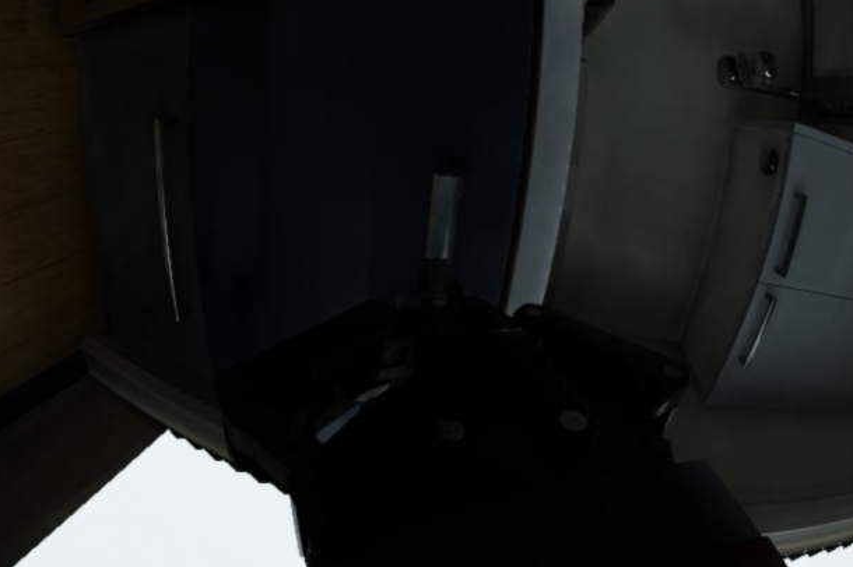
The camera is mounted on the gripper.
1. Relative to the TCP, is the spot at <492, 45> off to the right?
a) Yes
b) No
a)
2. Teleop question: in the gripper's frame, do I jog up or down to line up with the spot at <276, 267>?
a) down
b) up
a)
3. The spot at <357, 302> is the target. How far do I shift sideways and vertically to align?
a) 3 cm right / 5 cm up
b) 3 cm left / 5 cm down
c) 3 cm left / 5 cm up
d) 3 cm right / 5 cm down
b)
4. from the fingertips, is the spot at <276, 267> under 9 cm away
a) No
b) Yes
a)
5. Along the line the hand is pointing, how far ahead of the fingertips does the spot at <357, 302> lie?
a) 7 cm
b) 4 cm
a)
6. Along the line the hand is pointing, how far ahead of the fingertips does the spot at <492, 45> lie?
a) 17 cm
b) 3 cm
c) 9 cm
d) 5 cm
d)
